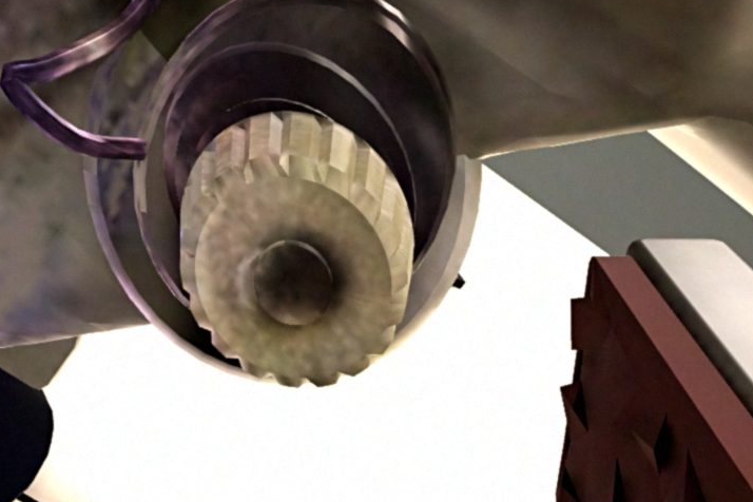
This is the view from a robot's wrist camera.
> the 3d offset from hand to pixel (324, 419) in hand frame
No need to be exact.
right 2 centimeters, down 17 centimeters, forward 31 centimeters
> How should I move, left or right, to get my gripper in line with pixel (40, 108)?
left
> In the camera on the hand, pixel (40, 108) is how much up or down from the gripper center line? No need to be exact.
up 1 centimeter
> Distance the end effector must still advance to draw even with pixel (40, 108)? No need to be exact.
~3 centimeters
